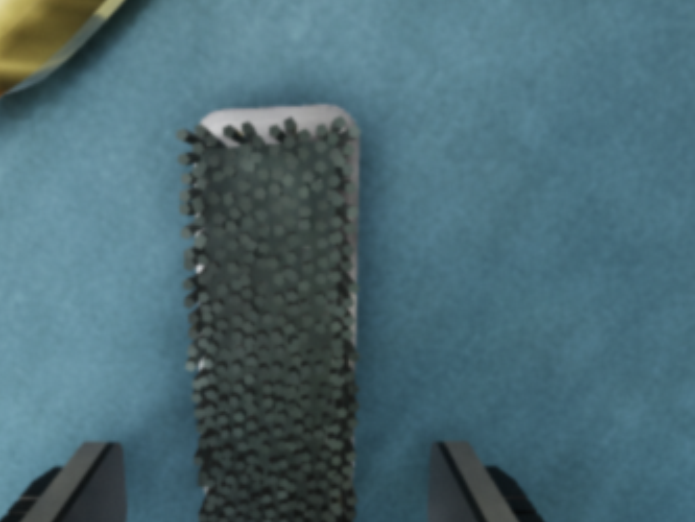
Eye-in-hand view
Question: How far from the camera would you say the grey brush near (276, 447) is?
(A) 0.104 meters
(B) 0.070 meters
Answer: (A)

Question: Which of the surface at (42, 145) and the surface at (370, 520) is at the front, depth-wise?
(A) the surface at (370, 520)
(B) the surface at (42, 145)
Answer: (B)

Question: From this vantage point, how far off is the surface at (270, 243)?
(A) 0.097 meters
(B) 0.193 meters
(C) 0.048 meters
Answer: (A)

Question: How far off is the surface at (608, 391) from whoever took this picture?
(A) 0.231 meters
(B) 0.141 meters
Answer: (B)

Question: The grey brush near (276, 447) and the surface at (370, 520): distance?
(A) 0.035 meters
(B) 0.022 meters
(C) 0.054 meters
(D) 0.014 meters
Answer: (C)

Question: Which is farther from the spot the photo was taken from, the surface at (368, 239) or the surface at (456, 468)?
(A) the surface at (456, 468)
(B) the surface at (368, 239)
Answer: (B)

